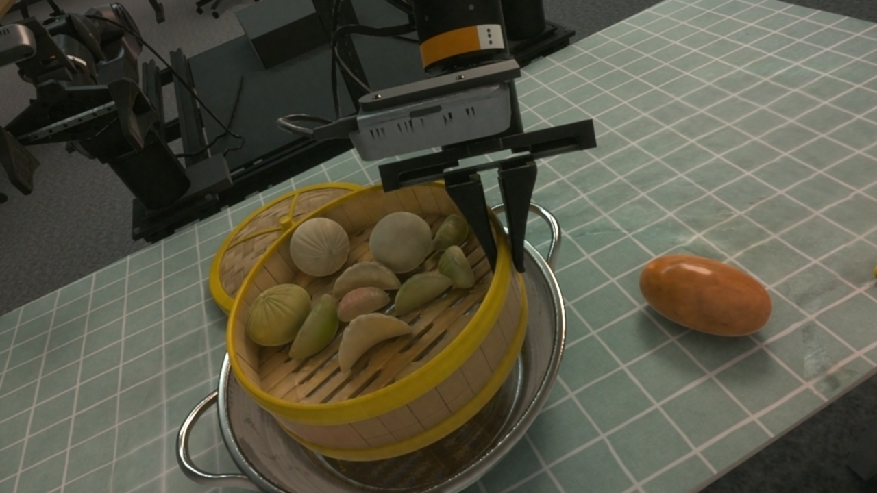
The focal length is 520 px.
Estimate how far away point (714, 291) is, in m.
0.38
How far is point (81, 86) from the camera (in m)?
0.54
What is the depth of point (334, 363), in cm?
38.2
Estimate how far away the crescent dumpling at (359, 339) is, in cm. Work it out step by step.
True size: about 4.5 cm
Edges: (338, 353), (395, 317)
Apparent size = sqrt((395 - 338)^2 + (353 - 317)^2) = 67 px
Distance from the camera = focal length * true size / apparent size = 520 * 4.5 / 67 = 34.9 cm
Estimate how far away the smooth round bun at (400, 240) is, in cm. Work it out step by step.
True size: about 4.7 cm
Edges: (375, 225), (426, 256)
Apparent size = sqrt((426 - 375)^2 + (256 - 225)^2) = 60 px
Distance from the camera = focal length * true size / apparent size = 520 * 4.7 / 60 = 40.7 cm
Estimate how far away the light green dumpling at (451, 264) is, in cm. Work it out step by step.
True size: about 3.2 cm
Edges: (445, 251), (463, 287)
Apparent size = sqrt((463 - 445)^2 + (287 - 251)^2) = 40 px
Distance from the camera = focal length * true size / apparent size = 520 * 3.2 / 40 = 41.6 cm
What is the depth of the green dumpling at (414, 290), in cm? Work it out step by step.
True size: about 4.2 cm
Edges: (394, 301), (444, 275)
Apparent size = sqrt((444 - 394)^2 + (301 - 275)^2) = 56 px
Distance from the camera = focal length * true size / apparent size = 520 * 4.2 / 56 = 39.0 cm
